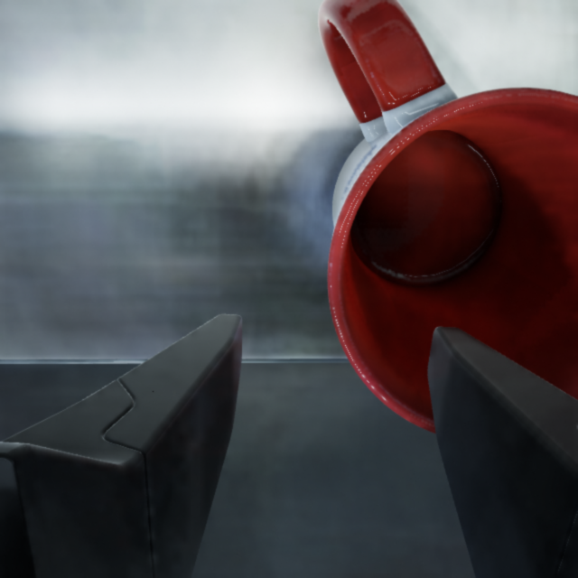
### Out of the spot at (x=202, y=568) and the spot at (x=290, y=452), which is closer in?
The spot at (x=202, y=568).

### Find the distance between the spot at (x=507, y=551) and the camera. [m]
0.078m.

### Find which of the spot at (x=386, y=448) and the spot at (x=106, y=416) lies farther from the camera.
The spot at (x=386, y=448).

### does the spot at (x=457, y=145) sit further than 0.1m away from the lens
Yep.

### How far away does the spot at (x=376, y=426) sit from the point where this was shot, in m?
0.217m.

